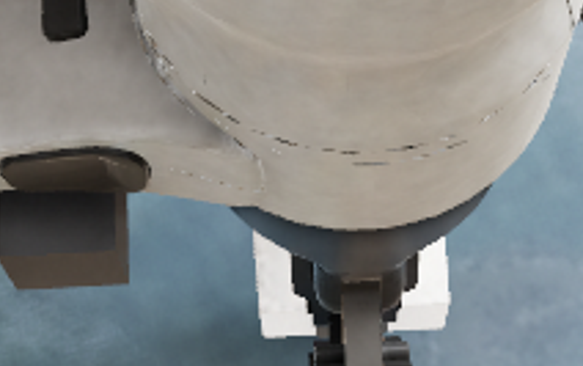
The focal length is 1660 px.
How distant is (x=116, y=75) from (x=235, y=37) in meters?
0.051

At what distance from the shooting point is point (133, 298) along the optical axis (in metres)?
0.571

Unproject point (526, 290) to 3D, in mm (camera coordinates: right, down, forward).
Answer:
(80, 36, 567)

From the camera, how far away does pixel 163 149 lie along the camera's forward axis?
1.046ft

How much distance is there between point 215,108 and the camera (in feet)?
1.000

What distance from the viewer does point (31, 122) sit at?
1.065ft

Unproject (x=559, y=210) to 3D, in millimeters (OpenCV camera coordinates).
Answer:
(92, 9, 576)

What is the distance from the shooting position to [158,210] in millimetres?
582

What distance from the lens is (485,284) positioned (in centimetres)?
56.8

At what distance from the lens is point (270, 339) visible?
564 millimetres

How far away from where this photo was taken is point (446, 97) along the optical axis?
29.0 centimetres

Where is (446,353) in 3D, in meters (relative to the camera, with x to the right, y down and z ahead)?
(0.052, 0.057, 0.560)

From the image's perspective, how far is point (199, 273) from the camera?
573mm
